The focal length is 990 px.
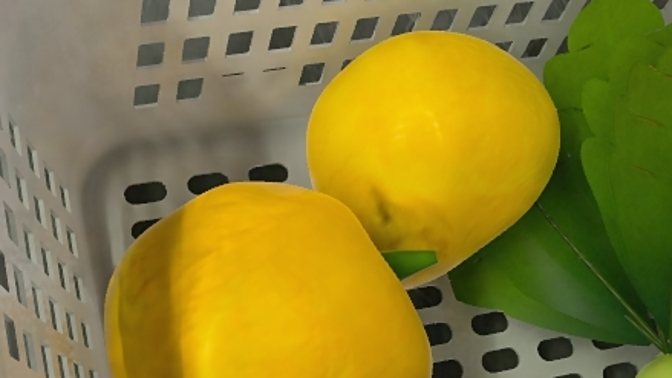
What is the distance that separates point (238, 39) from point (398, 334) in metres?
0.115

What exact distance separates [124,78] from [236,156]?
0.040m

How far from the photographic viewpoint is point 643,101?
216 mm

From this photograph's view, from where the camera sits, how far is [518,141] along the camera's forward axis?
209 mm

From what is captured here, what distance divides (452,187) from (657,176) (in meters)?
0.045

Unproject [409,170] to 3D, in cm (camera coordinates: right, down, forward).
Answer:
(1.5, -0.4, 20.8)

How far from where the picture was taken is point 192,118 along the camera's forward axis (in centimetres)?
24.0

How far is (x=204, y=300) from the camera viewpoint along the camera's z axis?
0.174 metres

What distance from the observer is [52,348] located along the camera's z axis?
0.555 feet

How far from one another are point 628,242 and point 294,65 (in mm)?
87

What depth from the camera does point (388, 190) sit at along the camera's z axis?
0.210 meters

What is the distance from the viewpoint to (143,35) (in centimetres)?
21.0

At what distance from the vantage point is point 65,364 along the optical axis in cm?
18.0

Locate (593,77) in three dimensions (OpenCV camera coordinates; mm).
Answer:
(61, -27, 244)
